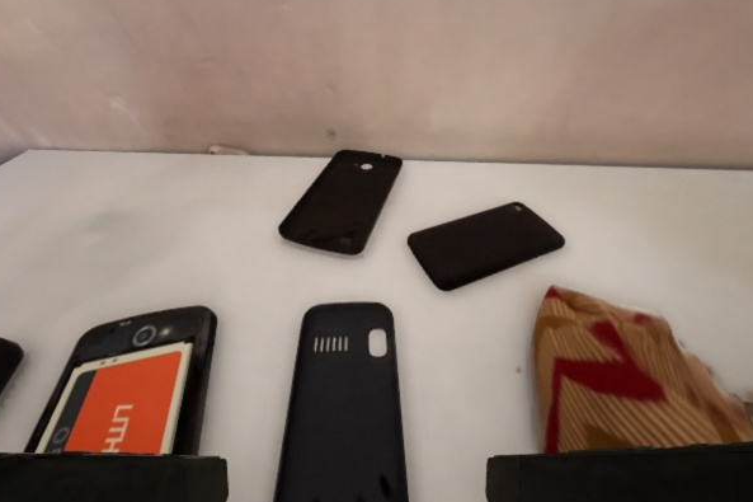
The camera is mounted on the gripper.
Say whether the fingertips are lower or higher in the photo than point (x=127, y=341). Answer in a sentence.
The fingertips are lower in the photo.
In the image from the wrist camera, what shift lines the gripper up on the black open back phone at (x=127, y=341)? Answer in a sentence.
To face the black open back phone at (x=127, y=341) head-on, the hand should translate 12.6cm to the left and 0.6cm up.
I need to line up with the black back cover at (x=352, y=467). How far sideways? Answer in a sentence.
The lateral shift required before the jaws line up with the black back cover at (x=352, y=467) is 0.4cm to the left.
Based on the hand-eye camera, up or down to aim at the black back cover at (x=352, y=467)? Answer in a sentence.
In the wrist camera image, pointing straight at the black back cover at (x=352, y=467) requires the gripper to move down.
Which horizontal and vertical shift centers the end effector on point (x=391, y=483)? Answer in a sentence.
Getting the TCP in line with point (x=391, y=483) takes 1.2cm to the right and 4.2cm down.
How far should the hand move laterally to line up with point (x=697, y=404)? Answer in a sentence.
Measured left/right from the fingertips, point (x=697, y=404) sits 11.9cm to the right.
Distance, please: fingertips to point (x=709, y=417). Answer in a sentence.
The straight-line distance between the gripper tips and point (x=709, y=417) is 12.1cm.
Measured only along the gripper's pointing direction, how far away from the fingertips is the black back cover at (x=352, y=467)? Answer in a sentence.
In the pointing direction, the distance still to close between the jaws and the black back cover at (x=352, y=467) is 3.7cm.
